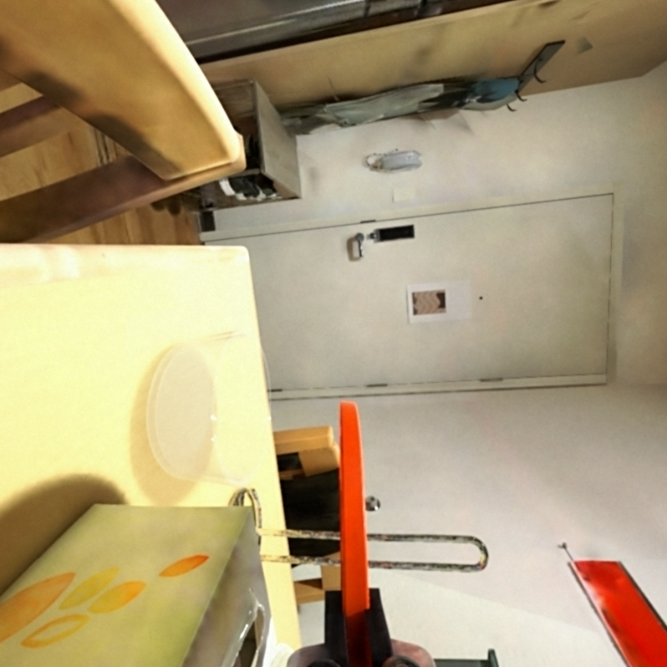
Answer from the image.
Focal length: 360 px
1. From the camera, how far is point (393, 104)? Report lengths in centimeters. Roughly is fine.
138 centimeters.
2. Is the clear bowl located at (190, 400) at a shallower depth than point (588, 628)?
Yes.
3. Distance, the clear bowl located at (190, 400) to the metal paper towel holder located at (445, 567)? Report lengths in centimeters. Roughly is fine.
37 centimeters.
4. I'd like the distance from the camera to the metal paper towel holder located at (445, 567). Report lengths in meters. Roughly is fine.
0.44 meters.
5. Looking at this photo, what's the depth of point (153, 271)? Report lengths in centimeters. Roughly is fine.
33 centimeters.
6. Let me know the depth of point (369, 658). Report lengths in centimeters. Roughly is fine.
12 centimeters.
